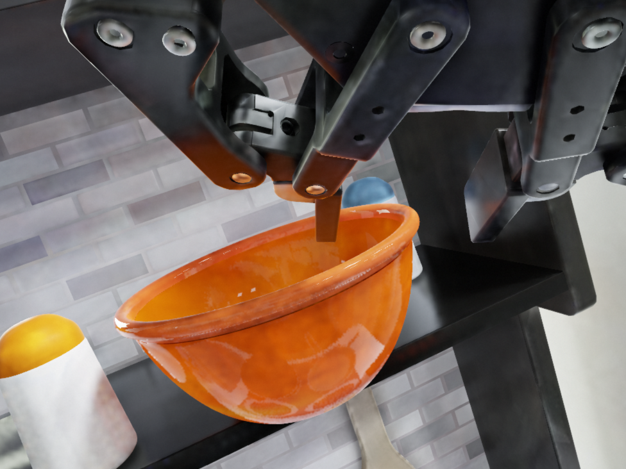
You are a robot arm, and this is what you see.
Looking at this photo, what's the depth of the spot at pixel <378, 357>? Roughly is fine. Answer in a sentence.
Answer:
The spot at pixel <378, 357> has a depth from the camera of 15 cm.
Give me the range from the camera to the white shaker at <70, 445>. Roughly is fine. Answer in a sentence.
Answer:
From where the picture was taken, the white shaker at <70, 445> is about 16 cm away.
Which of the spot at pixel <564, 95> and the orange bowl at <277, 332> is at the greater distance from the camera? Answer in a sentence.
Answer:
Between the spot at pixel <564, 95> and the orange bowl at <277, 332>, the one lying at greater depth is the orange bowl at <277, 332>.
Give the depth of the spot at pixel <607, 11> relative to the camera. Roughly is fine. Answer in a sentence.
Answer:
Along the camera's viewing axis, the spot at pixel <607, 11> is 7 cm out.
